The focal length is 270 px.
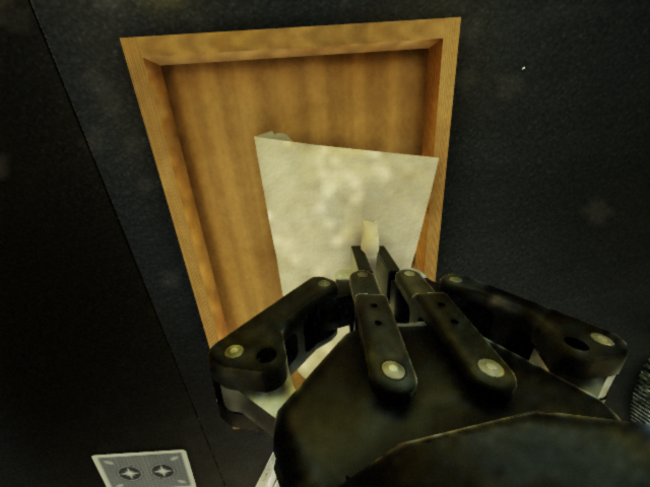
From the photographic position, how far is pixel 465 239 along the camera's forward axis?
204 mm

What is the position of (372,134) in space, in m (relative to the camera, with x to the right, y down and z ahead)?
(0.028, -0.065, 0.165)

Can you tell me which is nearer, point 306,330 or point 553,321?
point 553,321

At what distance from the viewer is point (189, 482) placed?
0.940 ft

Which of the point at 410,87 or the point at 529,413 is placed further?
the point at 410,87

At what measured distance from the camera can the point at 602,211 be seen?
20.2 centimetres

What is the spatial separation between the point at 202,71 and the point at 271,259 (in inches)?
4.56

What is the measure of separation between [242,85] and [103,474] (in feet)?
1.25

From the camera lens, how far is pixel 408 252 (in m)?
0.16

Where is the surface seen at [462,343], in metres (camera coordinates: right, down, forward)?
(0.039, 0.028, 0.077)

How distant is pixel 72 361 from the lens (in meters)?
0.22

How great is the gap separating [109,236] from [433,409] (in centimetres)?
21.5

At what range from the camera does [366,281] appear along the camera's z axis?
119mm

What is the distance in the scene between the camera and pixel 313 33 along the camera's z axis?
0.13 m

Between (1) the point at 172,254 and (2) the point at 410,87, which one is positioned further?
(1) the point at 172,254

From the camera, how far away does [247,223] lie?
181 mm

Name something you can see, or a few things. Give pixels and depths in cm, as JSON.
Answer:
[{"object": "wooden tray", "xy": [172, 172], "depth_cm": 15.0}]

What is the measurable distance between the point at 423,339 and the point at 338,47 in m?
0.14
